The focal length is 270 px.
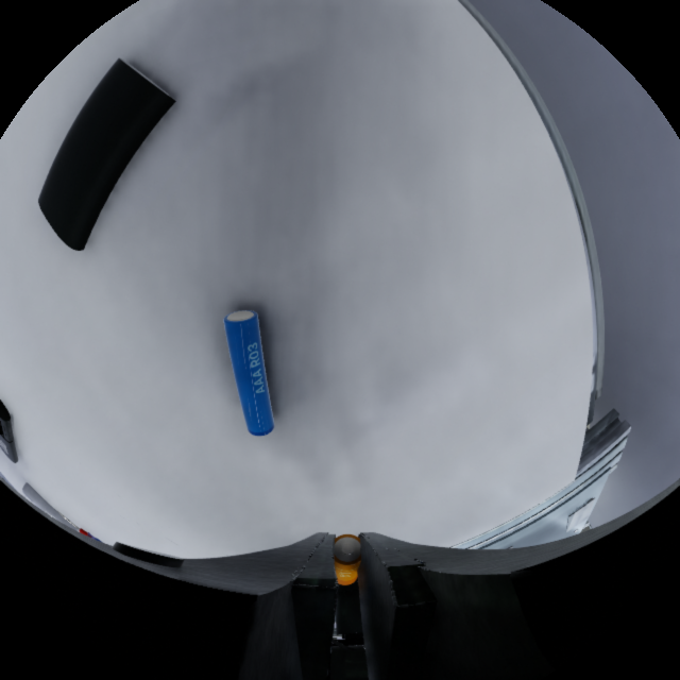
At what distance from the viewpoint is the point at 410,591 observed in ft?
0.058

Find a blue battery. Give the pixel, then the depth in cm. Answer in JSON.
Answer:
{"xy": [242, 334], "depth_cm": 7.2}

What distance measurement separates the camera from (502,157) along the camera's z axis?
0.195 ft

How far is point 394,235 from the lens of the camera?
0.071 meters

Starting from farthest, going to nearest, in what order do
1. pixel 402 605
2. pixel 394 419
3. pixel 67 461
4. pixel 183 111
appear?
pixel 67 461 > pixel 394 419 > pixel 183 111 > pixel 402 605

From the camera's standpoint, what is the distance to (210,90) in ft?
0.161

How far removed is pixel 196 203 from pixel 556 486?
276 millimetres

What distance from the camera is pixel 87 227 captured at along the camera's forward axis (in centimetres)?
6.0

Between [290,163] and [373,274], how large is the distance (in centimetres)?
4.0

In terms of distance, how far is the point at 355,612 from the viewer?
16.9cm

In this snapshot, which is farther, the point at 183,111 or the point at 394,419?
the point at 394,419

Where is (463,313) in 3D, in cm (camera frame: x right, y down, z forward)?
(4.0, -0.8, 8.2)

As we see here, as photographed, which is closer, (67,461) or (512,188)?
(512,188)

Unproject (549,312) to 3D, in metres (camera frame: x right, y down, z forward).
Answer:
(0.080, -0.010, 0.082)

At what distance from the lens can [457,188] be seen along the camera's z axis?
0.065m

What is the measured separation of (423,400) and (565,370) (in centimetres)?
7.3

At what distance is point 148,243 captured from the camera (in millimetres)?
68

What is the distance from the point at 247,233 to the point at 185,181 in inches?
1.05

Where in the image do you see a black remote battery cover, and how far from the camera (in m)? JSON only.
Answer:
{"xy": [82, 179], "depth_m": 0.049}
